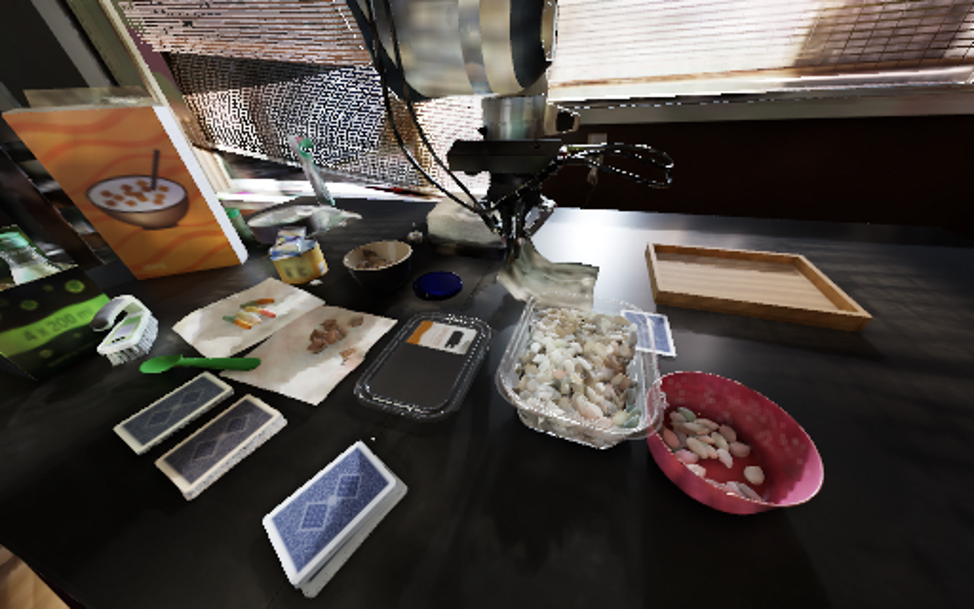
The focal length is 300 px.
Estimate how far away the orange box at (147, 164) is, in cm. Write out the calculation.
Actual size ≈ 22.6 cm
Edges: (85, 216), (182, 136)
Apparent size = √((182 − 85)² + (216 − 136)²) = 126 px
Depth = focal length × actual size / apparent size = 300 × 22.6 / 126 = 53.8 cm
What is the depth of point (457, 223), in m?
0.611
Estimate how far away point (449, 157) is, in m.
0.353
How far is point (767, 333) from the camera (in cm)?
40.3
